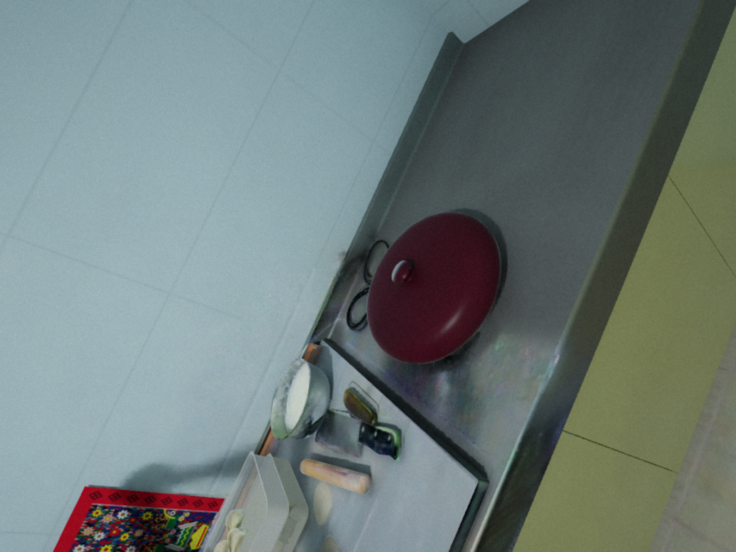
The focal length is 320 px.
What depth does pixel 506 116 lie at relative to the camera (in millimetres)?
716

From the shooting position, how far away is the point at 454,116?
883mm

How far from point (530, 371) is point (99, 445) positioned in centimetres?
91.1

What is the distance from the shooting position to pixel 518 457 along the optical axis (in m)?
0.431

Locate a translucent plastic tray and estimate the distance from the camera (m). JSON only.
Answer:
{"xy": [262, 523], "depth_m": 0.591}

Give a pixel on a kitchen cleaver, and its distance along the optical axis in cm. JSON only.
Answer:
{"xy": [340, 425], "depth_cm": 67.9}

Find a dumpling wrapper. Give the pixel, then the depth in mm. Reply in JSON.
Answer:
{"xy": [321, 511], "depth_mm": 622}

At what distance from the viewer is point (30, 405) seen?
0.626 m

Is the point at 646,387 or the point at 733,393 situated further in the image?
the point at 733,393

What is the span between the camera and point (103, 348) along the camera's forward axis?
26.58 inches

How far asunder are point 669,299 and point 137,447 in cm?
116.8

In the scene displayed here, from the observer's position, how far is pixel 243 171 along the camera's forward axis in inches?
30.12

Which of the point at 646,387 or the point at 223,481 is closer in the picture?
the point at 646,387

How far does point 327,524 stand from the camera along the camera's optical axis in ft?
1.961

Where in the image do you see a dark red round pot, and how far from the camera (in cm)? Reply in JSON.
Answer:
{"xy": [418, 310], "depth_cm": 53.0}

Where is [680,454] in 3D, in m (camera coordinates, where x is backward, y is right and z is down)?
(-0.771, 0.688, 0.397)

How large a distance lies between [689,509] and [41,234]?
1.573 meters

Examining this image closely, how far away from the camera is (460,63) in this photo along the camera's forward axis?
3.217ft

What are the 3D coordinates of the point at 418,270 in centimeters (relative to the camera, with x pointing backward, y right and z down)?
(-57.2, 8.6, -1.0)

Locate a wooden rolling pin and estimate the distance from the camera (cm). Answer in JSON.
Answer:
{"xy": [318, 469], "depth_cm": 63.4}

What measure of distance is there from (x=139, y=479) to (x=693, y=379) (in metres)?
1.282

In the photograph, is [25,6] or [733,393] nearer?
[25,6]
